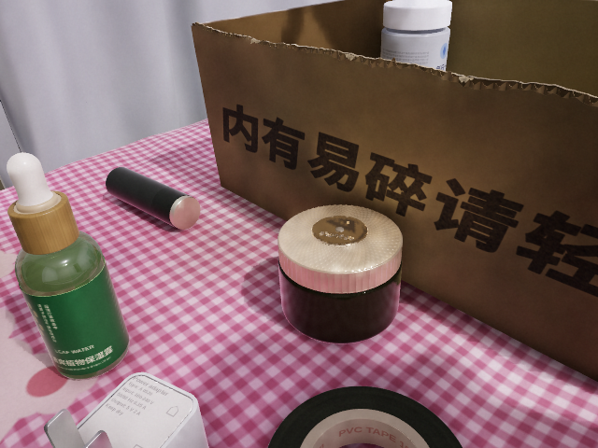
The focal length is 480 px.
range to the black tube located at (175, 214): 281mm
front-most of pixel (534, 428), pixel (154, 48): pixel (534, 428)
depth reading for the green dropper bottle located at (81, 295): 177mm
the gold lid dark jar located at (377, 313) range from camera: 201mm
range to pixel (580, 98): 145mm
